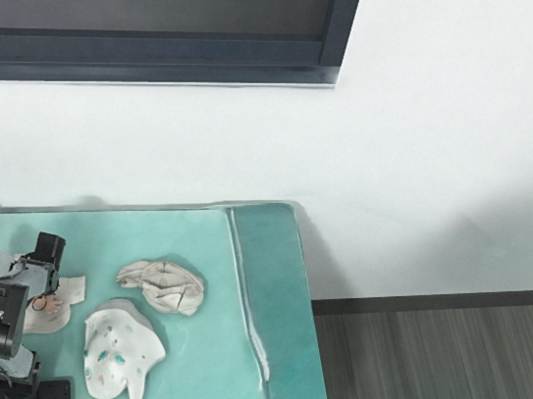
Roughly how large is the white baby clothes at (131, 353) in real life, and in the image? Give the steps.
True span ≈ 17.8 cm
Endpoints: (83, 352), (165, 354)
Apparent span = sqrt((165 - 83)^2 + (354 - 352)^2) = 82 px
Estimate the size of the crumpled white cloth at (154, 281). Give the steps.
True span ≈ 20.7 cm
Endpoints: (124, 266), (200, 304)
Apparent span = sqrt((200 - 124)^2 + (304 - 266)^2) = 85 px
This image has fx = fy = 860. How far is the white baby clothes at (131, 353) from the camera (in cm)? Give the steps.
Distance = focal length * true span / apparent span = 860 * 17.8 / 82 = 186.7 cm
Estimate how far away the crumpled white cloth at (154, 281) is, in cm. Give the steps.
Distance = focal length * true span / apparent span = 860 * 20.7 / 85 = 209.4 cm
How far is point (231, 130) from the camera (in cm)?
201.7
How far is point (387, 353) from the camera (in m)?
2.814
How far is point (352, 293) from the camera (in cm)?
277.7
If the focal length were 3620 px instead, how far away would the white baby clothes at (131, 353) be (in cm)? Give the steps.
Distance = focal length * true span / apparent span = 3620 * 17.8 / 82 = 785.8 cm
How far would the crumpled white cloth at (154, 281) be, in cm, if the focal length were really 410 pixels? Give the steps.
Distance = focal length * true span / apparent span = 410 * 20.7 / 85 = 99.8 cm
